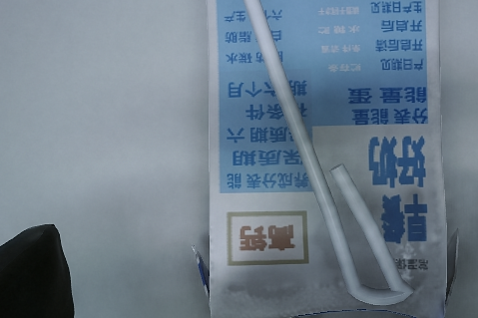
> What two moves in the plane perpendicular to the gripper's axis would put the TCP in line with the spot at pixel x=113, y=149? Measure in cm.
6.4 cm left, 1.5 cm down
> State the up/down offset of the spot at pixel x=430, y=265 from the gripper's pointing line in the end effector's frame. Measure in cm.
2.5 cm down
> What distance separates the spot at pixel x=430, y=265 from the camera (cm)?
16.7 cm
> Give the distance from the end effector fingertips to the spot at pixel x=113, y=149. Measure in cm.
10.5 cm
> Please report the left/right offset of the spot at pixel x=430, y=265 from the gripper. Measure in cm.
3.2 cm right
